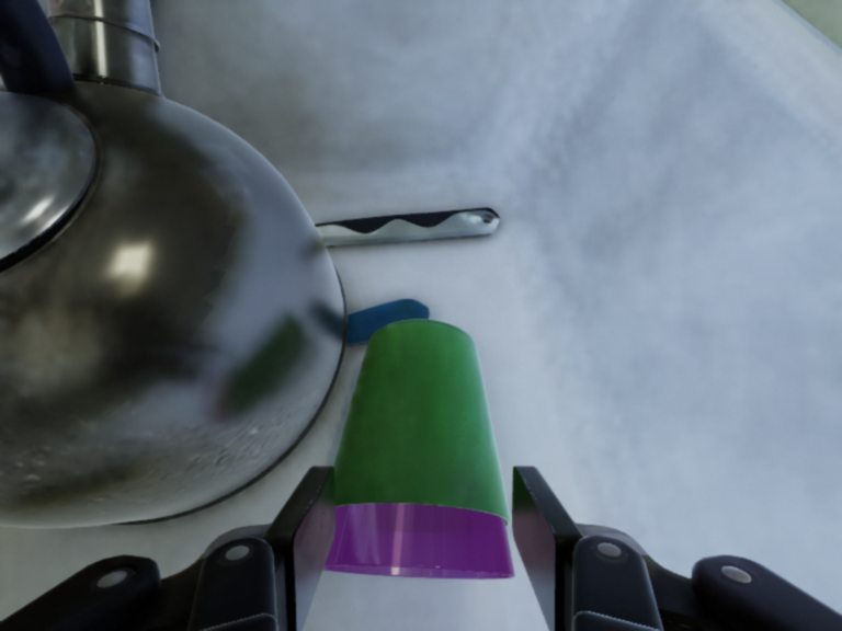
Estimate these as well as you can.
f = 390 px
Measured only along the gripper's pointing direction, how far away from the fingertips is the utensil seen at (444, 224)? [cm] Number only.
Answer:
16.1
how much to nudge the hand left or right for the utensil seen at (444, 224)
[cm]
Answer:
right: 1.6
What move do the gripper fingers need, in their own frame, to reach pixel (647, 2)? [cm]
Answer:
right: 9.9, up: 18.9, forward: 6.1
